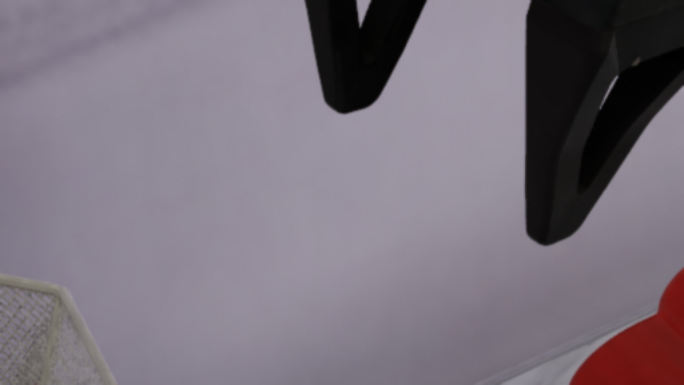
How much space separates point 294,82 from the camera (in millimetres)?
1062

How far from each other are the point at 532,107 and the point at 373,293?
0.515 meters

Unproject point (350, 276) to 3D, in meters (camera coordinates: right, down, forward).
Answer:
(0.004, 0.035, 1.094)

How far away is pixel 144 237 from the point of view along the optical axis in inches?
41.93

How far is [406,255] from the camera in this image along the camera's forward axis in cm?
109.8

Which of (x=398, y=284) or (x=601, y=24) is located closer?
(x=601, y=24)

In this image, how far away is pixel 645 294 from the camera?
113.1 cm

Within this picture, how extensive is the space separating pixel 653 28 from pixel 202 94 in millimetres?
497

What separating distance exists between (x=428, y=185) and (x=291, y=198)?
0.059 m

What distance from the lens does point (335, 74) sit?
0.648 metres

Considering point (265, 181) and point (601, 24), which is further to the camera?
point (265, 181)

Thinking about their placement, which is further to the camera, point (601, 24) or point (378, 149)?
point (378, 149)

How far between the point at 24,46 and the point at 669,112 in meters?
0.281

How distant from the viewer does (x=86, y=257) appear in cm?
106.1

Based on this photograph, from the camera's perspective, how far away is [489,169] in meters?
1.096

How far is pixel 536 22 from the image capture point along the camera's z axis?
0.568 meters

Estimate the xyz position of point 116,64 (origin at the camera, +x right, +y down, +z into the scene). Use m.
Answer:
(-0.091, -0.052, 1.040)
